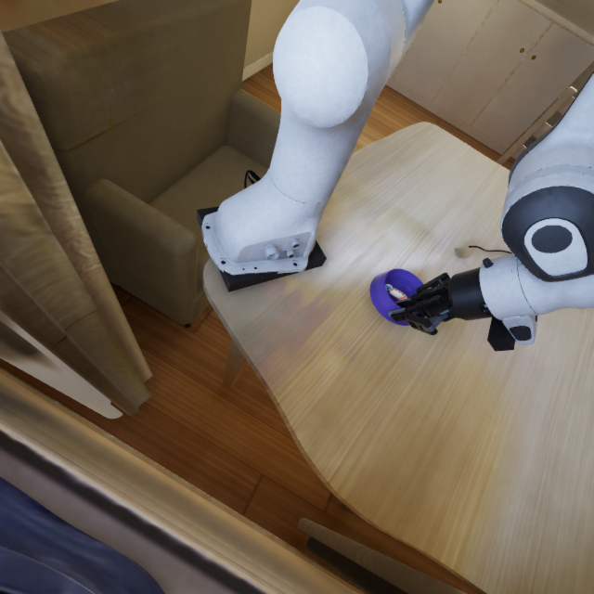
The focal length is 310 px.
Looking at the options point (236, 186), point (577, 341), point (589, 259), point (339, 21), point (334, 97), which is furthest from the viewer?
point (236, 186)

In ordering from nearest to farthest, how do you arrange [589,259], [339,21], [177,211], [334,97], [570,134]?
[339,21] < [334,97] < [589,259] < [570,134] < [177,211]

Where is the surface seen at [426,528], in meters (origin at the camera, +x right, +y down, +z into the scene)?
(0.193, 0.346, 0.460)

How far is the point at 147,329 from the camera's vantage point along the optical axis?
1202 mm

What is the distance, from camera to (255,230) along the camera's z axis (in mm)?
502

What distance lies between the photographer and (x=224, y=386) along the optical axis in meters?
1.184

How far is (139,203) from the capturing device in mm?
753

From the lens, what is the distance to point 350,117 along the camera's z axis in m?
0.301

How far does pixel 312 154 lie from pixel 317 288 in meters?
0.272

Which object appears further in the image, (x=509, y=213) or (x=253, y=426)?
(x=253, y=426)

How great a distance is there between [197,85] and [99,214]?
0.468 meters

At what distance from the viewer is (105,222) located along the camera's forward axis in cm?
78.3

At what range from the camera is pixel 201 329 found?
1263 mm

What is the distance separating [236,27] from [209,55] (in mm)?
135

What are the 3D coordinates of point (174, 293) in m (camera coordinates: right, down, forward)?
(-0.365, -0.010, 0.921)

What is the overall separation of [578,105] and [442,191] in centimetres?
58.7

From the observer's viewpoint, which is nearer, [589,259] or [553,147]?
[589,259]

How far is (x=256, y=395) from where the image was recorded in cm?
120.2

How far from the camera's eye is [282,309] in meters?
0.565

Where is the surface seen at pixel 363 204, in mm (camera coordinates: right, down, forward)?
(166, -231, 770)

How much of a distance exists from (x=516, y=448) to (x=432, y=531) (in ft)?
0.781

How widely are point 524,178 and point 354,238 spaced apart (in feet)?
1.244

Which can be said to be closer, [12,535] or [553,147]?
[12,535]
